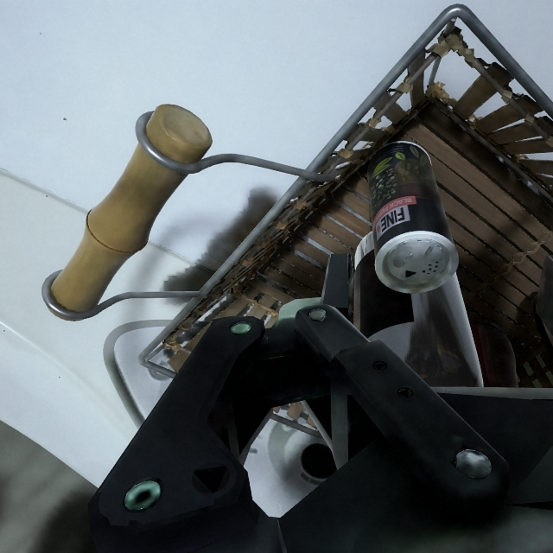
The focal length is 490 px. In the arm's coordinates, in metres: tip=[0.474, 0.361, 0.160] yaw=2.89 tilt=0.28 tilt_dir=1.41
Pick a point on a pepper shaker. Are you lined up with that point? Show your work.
Pepper shaker: pixel (395, 172)
Going straight down, the gripper lands at: (404, 114)
Gap right in the image ≈ -0.005 m
Gap up in the image ≈ -0.025 m
Image right, in the arm's axes = (cos(yaw), sin(yaw)) = (cos(2.89), sin(2.89)) = (-0.969, 0.249)
Image up, in the arm's axes = (-sin(yaw), cos(yaw)) = (-0.249, -0.969)
Move = gap right × image right + gap up × image up = -0.005 × (-0.969, 0.249) + (-0.025) × (-0.249, -0.969) = (0.011, 0.023) m
Target = tip + move = (0.474, 0.361) + (0.011, 0.023) = (0.485, 0.384) m
Length of the move = √(0.011² + 0.023²) = 0.025 m
Lined up (within 0.02 m)? 0.025 ≥ 0.02, so no
